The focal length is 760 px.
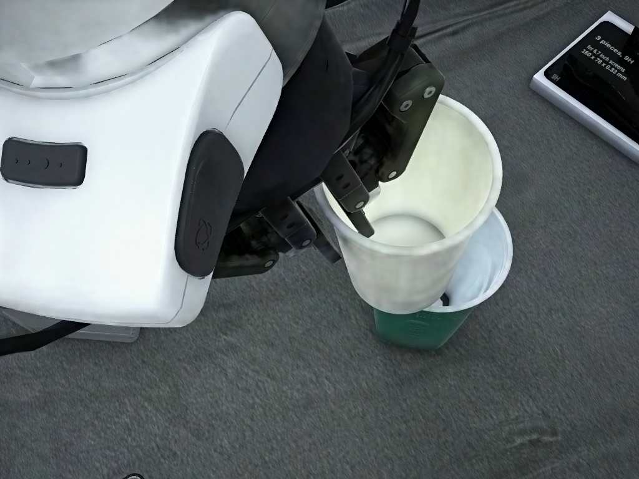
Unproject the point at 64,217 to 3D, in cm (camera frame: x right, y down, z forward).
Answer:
(-5.4, -0.5, 16.1)

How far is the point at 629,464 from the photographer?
544mm

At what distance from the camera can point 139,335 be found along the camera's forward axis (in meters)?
0.58

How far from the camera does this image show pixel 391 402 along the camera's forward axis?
22.11 inches

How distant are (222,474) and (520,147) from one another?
374 millimetres

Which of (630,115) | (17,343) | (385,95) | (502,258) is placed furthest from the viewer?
(630,115)

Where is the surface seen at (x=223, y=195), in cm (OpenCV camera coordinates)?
(-2.2, -1.0, 17.3)

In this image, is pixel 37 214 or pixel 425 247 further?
pixel 425 247

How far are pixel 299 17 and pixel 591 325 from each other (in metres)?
0.48

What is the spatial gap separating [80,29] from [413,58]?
16.3 centimetres

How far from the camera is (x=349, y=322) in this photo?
1.936 ft

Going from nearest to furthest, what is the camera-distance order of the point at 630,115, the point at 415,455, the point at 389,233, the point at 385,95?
the point at 385,95 → the point at 389,233 → the point at 415,455 → the point at 630,115

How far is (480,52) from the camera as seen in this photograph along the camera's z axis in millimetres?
726

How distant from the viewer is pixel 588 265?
2.028 ft

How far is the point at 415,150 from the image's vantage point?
0.41 metres

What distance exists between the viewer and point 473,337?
1.927ft

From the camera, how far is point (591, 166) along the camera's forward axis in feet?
2.18

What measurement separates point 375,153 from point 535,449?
32.3 cm

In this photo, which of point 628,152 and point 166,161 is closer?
point 166,161

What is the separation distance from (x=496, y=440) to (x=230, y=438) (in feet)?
0.63

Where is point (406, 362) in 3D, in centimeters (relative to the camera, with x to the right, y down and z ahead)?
(6.6, 9.3, 57.8)

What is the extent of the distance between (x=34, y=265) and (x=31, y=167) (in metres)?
0.02

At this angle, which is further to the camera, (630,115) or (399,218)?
(630,115)
